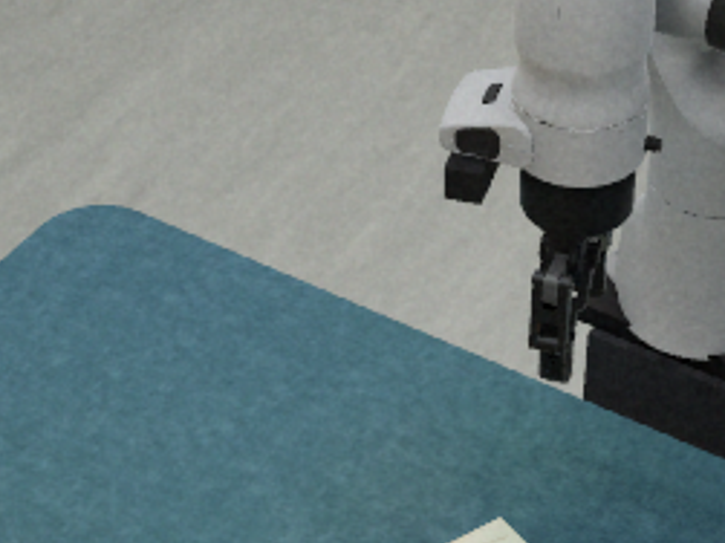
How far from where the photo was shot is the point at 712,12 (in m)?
1.607

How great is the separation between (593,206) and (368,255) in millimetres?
1767

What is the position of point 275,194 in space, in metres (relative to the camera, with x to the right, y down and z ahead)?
(-0.117, -0.103, 3.510)

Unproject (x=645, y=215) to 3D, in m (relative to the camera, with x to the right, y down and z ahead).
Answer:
(0.233, -0.046, 2.134)

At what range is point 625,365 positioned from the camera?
220.0 cm

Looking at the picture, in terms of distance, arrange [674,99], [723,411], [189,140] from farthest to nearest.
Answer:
1. [189,140]
2. [723,411]
3. [674,99]

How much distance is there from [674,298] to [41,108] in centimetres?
169.4

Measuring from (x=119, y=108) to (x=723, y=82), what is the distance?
5.708 ft

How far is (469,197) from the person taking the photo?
1665 mm

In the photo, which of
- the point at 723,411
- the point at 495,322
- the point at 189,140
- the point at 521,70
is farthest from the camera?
the point at 189,140

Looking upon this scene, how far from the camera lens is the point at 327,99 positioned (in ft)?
12.044

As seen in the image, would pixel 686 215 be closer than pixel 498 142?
No

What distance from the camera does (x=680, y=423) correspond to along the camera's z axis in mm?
2203

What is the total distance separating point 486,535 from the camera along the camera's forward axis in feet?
6.417

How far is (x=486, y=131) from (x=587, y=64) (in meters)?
0.097

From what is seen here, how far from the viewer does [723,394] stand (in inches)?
84.81

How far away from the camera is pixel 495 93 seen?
5.445 feet

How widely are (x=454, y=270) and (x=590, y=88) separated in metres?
1.808

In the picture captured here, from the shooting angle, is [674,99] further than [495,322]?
No

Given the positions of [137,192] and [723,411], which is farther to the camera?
[137,192]

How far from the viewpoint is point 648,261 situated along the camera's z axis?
2.144m

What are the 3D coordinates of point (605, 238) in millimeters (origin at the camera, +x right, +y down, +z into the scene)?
(162, -22, 1729)

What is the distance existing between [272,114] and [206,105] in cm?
9.6
